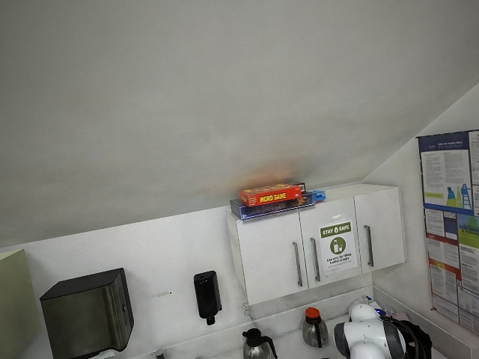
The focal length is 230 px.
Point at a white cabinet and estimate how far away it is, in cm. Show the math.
Pixel: (337, 217)
Endpoints: (325, 201), (335, 281)
Size in pixels = √((335 - 325)² + (281 - 201)²) = 81 px
True size ≈ 46.0 cm
Depth = focal length × true size / size in pixels = 230 × 46.0 / 81 = 130.6 cm
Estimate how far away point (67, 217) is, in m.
1.122
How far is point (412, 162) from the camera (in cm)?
130.3
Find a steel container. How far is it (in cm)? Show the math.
Pixel: (253, 346)
Endpoints: (243, 345), (273, 345)
Size in pixels = 273 - 243 = 30 px
True size ≈ 18.7 cm
Depth = focal length × true size / size in pixels = 230 × 18.7 / 30 = 143.4 cm
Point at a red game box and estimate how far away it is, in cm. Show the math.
Pixel: (256, 200)
Endpoints: (240, 199), (300, 188)
Size in pixels = √((300 - 240)² + (199 - 188)²) = 61 px
True size ≈ 31.9 cm
Depth = focal length × true size / size in pixels = 230 × 31.9 / 61 = 120.3 cm
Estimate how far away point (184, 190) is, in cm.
116.9
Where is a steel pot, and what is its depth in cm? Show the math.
Pixel: (317, 328)
Endpoints: (315, 318), (315, 346)
Size in pixels = 346 - 318 = 28 px
True size ≈ 17.0 cm
Depth = focal length × true size / size in pixels = 230 × 17.0 / 28 = 139.6 cm
